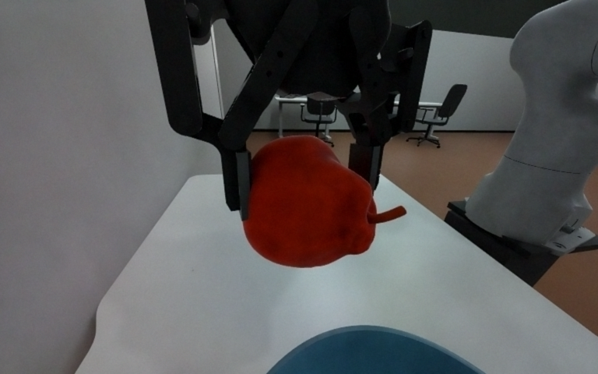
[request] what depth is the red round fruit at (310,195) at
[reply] ~9.2 centimeters
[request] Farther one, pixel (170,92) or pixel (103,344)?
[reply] Pixel (103,344)
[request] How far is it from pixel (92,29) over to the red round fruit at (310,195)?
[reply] ~38.7 centimeters
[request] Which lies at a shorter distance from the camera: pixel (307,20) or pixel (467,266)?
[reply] Pixel (307,20)
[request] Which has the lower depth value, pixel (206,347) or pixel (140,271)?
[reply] Pixel (206,347)
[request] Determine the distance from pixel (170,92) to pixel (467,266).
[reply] ~44.7 centimeters
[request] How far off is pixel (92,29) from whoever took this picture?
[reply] ~26.0 centimeters
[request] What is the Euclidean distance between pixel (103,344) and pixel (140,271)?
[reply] ~9.6 centimeters
